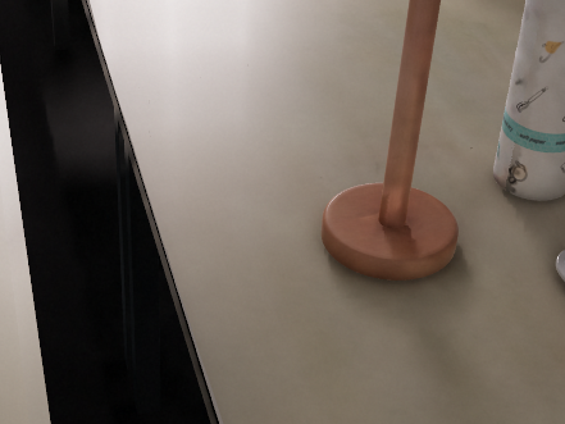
### What's the depth to the white paper towel roll seen at 564,94? Answer in a sentence.
I'd estimate 102.7 centimeters.

### The white paper towel roll seen at 564,94 is how far from the spot at pixel 139,182? Tell me briefly.
About 43.0 centimeters apart.

### How far is the spot at pixel 436,87 from the spot at pixel 551,57? Tell me briefly.
Roughly 28.3 centimeters in a straight line.

